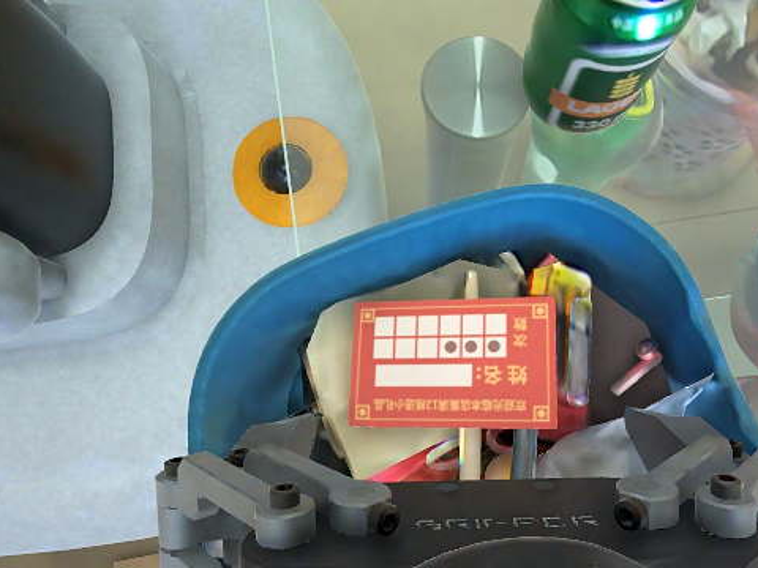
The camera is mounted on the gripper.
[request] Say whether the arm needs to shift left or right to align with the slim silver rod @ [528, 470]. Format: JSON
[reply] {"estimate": "right"}
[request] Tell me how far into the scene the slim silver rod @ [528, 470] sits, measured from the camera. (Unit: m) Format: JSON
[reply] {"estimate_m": 0.268}
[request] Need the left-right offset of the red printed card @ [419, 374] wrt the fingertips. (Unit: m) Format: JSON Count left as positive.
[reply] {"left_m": 0.017}
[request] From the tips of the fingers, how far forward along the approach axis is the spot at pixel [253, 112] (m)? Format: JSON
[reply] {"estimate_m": 0.346}
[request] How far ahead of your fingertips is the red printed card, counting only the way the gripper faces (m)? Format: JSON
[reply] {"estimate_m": 0.054}
